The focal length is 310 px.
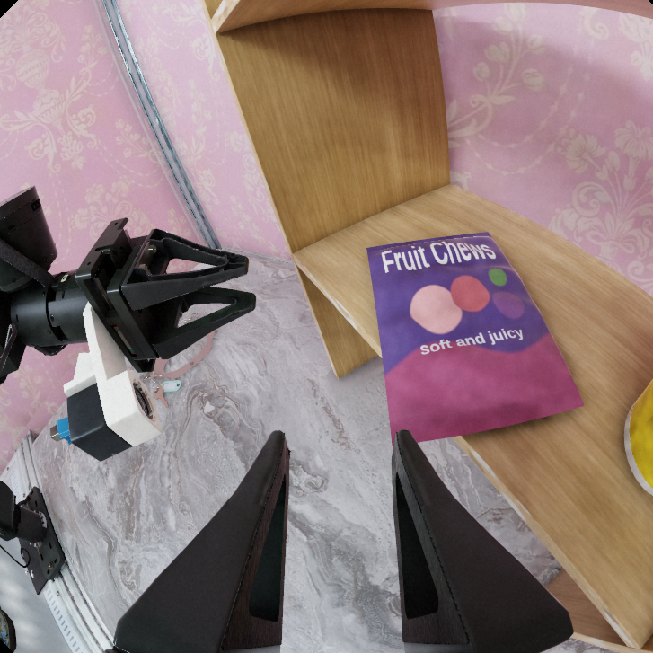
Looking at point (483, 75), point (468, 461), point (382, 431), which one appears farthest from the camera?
point (382, 431)

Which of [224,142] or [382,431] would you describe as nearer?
[382,431]

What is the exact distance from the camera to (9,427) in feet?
1.507

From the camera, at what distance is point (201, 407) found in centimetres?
45.0

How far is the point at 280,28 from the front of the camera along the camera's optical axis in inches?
5.97

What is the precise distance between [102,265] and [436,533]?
0.213 meters

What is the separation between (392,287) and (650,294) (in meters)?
0.363

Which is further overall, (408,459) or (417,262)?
(417,262)

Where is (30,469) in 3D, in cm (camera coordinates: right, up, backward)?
(-66.4, -31.6, -42.6)

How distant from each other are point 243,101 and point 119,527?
0.543 metres

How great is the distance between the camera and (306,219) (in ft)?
0.869

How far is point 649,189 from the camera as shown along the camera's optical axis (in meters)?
0.174

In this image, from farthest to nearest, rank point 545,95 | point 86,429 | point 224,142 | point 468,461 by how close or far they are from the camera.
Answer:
point 224,142 → point 468,461 → point 545,95 → point 86,429

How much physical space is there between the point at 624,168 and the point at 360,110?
0.275 m

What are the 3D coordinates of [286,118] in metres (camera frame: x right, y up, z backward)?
(-0.031, 0.158, -0.201)

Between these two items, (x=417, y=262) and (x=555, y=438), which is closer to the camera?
(x=555, y=438)

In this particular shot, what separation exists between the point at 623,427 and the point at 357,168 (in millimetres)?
278

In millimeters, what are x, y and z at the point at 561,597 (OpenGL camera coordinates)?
(198, -231, -138)

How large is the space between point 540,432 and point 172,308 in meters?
0.244

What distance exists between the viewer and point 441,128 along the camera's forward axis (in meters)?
0.264

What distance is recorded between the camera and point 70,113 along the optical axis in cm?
40.0

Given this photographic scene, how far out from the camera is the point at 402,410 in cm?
14.7

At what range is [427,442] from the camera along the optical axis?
339mm
